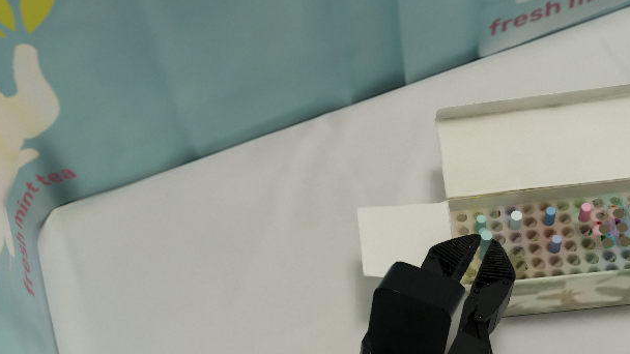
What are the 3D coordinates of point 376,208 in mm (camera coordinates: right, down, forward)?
(50, 26, 833)

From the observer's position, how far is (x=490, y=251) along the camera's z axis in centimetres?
78.3

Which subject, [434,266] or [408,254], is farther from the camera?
[408,254]

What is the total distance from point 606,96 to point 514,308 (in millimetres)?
191

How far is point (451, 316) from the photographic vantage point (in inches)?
22.42

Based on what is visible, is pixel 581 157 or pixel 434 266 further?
pixel 581 157

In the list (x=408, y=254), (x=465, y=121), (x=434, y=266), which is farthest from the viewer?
(x=465, y=121)

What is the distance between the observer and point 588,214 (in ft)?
2.710

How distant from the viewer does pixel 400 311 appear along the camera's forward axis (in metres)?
0.581

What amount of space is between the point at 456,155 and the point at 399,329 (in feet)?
0.957

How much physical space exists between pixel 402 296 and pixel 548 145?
0.320 metres

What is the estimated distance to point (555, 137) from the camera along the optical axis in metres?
0.849

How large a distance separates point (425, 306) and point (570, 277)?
10.34 inches

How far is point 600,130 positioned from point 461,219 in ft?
0.436

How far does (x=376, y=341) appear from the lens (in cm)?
60.1

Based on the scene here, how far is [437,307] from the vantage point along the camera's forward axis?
56.9cm

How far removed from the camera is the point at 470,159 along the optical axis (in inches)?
33.42

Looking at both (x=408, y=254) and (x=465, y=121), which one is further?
(x=465, y=121)

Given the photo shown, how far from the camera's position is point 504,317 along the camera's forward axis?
2.825 ft

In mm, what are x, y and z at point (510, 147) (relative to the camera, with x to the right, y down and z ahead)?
(160, -24, 850)

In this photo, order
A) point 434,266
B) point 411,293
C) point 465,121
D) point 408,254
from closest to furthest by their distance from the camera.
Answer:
point 411,293 < point 434,266 < point 408,254 < point 465,121

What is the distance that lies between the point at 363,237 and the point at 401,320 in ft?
0.782

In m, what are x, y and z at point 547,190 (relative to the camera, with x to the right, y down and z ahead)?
(0.187, 0.011, 0.835)
